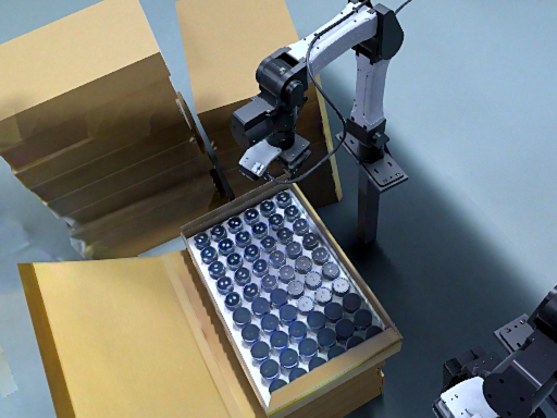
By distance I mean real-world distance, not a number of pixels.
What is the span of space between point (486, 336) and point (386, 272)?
0.325 metres

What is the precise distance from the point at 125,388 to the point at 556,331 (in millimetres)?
763

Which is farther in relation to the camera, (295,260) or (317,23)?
(317,23)

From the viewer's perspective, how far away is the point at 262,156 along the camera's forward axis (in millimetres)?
1115

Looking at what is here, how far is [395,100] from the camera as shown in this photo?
6.768 ft

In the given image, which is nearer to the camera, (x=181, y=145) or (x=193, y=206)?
(x=181, y=145)

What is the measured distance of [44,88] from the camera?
4.692 ft

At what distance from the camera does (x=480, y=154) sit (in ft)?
6.132

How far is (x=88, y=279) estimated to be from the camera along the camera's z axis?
123.2 cm

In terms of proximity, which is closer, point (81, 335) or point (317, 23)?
point (81, 335)

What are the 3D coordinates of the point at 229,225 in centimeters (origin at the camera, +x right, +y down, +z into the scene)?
(-11.7, 4.0, 137.0)

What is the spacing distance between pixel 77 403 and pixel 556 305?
2.596 ft

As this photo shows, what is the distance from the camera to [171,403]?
3.652 feet

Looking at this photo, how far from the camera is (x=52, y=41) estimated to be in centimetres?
152.9

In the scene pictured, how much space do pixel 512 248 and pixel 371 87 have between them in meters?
0.759

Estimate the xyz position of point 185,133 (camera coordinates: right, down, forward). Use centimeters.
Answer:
(-26.6, -21.6, 165.7)

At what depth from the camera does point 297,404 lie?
3.731 feet
